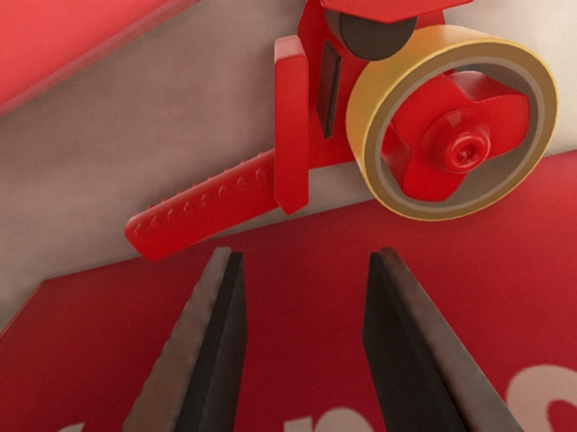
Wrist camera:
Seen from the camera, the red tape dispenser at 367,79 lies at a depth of 170mm.
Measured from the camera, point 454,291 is 158mm away.
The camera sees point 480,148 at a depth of 150mm.
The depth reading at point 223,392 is 62mm.
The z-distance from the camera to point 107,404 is 160mm.
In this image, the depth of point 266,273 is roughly 204mm.
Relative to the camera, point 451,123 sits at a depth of 155mm.
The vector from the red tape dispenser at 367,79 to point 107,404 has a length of 199mm.
